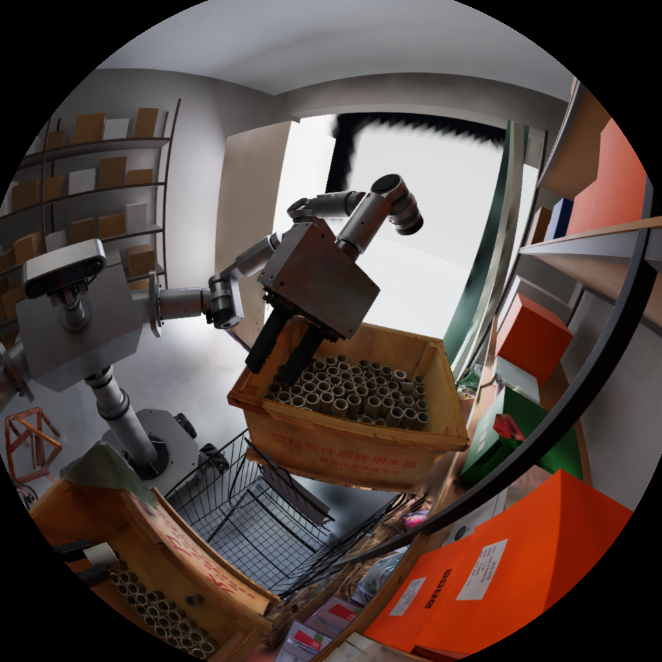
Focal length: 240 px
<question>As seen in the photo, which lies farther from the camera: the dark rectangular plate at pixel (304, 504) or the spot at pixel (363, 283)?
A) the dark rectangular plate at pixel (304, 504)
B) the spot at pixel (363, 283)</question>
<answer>A</answer>
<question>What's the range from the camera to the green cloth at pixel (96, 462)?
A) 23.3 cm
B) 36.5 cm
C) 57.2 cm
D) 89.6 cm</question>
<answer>A</answer>
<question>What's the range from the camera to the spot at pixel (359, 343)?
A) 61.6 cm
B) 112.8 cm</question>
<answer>A</answer>
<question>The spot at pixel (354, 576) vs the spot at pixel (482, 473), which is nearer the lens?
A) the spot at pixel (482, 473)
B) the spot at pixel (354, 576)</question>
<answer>A</answer>
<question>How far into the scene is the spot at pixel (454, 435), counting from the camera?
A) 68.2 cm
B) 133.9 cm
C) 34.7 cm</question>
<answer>C</answer>
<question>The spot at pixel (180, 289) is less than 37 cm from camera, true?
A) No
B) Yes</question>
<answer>A</answer>
